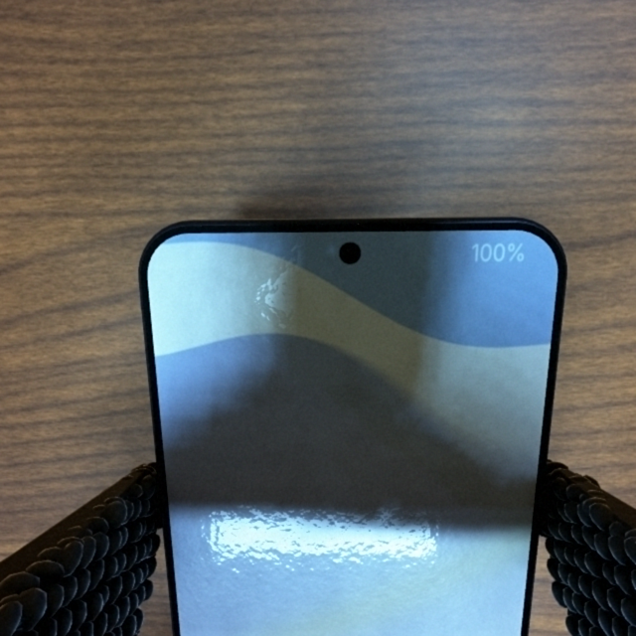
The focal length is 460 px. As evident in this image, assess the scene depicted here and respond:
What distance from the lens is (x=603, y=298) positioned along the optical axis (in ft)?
0.484

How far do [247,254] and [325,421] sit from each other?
34 mm

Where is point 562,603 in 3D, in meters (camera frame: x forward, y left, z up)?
(0.085, -0.046, -0.053)

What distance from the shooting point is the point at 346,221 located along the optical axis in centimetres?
7.8

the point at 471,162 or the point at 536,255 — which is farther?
the point at 471,162

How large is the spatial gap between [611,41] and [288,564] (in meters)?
0.162

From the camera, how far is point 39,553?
2.51 inches

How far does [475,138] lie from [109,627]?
14.6 cm

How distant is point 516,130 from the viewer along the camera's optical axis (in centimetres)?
13.7

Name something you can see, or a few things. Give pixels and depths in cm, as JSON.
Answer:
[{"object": "phone", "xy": [343, 428], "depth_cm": 8.6}]

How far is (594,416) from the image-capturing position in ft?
0.514

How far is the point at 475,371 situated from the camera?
3.27 inches

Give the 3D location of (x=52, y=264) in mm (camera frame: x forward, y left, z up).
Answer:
(153, 89, 18)

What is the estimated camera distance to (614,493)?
16.3 cm

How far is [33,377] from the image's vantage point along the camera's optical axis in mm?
163

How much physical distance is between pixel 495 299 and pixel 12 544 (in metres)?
0.202

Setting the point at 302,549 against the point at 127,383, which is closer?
the point at 302,549
